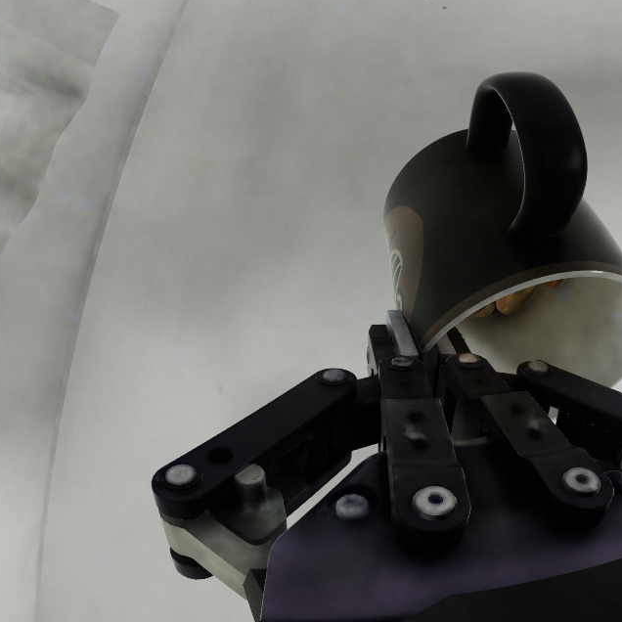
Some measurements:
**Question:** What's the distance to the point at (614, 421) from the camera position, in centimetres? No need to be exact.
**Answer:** ~9 centimetres

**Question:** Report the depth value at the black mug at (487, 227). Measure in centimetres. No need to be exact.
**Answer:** ~14 centimetres

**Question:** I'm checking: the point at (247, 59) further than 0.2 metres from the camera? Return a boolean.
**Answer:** True

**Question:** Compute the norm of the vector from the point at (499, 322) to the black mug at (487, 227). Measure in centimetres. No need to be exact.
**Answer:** ~9 centimetres

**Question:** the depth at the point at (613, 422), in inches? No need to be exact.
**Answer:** ~4 inches

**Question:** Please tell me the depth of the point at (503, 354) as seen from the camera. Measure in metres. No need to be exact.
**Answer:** ~0.20 metres

